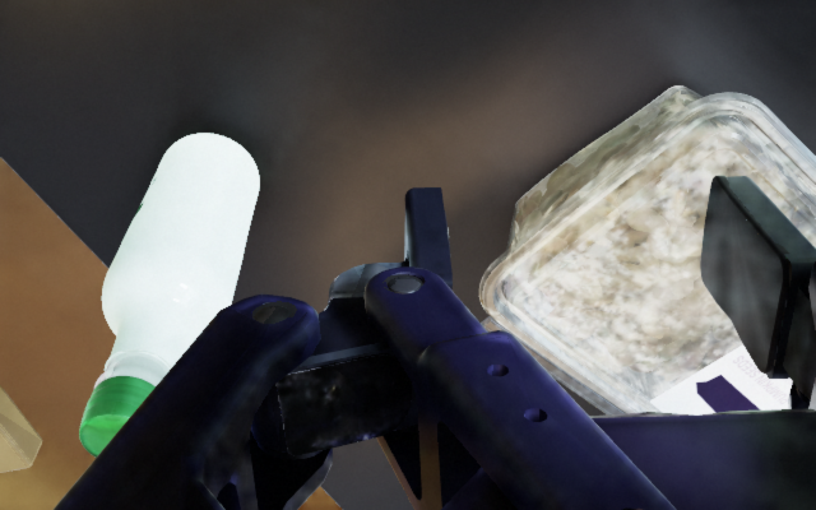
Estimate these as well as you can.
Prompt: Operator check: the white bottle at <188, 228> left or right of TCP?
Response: left

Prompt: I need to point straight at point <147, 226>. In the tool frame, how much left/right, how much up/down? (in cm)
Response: left 13.4, down 6.9

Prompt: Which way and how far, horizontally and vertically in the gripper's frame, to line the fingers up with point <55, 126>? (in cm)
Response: left 19.5, down 5.4

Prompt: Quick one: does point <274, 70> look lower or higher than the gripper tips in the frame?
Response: higher

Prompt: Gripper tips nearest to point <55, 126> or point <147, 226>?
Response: point <147, 226>

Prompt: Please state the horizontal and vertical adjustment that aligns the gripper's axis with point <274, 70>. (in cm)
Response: left 9.1, down 2.7

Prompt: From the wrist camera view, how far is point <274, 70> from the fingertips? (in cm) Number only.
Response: 24.2

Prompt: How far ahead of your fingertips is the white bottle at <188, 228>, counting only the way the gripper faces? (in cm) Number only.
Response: 15.0

